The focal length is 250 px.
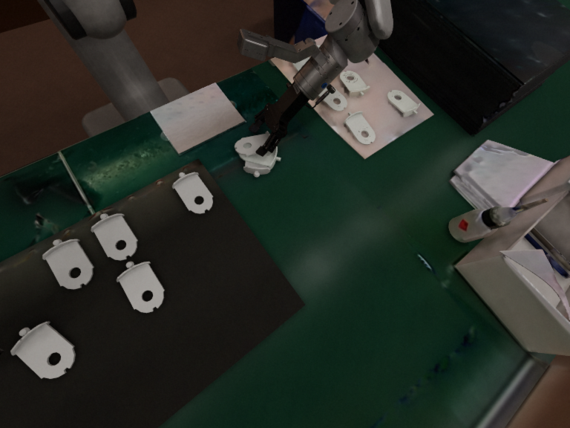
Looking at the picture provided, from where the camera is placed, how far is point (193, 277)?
0.465m

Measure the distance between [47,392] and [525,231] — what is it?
0.852 m

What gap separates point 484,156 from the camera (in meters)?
0.620

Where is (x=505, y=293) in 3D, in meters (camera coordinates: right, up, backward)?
(0.416, -0.149, -0.466)

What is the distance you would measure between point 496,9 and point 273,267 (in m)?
0.815

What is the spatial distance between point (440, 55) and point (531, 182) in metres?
0.385

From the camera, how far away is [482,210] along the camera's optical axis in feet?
1.646

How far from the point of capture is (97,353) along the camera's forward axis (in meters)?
0.409

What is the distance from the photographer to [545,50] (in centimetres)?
56.8

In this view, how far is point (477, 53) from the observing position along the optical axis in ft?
1.815

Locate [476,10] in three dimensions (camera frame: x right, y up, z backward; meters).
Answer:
(0.458, 0.486, -0.590)

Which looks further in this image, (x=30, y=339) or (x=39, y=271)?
(x=39, y=271)

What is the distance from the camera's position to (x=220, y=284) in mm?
466

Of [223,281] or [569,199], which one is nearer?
[223,281]

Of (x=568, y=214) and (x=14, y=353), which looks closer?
(x=14, y=353)

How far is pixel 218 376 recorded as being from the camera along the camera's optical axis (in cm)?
41.8

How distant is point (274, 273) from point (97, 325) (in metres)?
0.315
